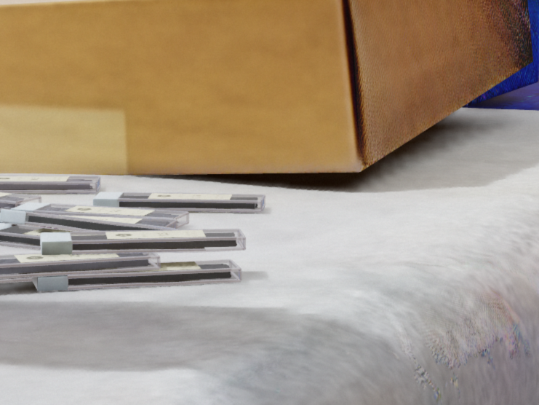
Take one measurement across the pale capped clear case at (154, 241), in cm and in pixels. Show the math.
Real size ≈ 7.4 cm
Opposite edges: (40, 243), (245, 240)
Size in pixels = √((245 - 40)² + (243 - 240)²) = 205 px
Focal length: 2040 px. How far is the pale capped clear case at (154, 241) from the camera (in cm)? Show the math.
Distance from the camera = focal length · real size / size in pixels = 2040 · 7.4 / 205 = 73.6 cm
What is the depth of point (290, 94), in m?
0.928
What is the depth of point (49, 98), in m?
0.977
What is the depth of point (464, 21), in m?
1.053
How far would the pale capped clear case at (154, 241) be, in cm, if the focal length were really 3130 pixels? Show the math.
Distance from the camera = focal length · real size / size in pixels = 3130 · 7.4 / 205 = 113.0 cm
